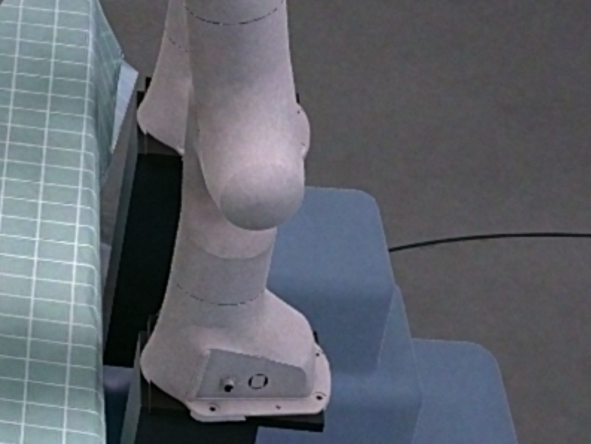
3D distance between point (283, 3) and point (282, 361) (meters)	0.47
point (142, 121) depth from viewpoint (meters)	4.27
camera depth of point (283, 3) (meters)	3.58
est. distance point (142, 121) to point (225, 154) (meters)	0.68
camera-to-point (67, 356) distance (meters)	3.89
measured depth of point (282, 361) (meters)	3.83
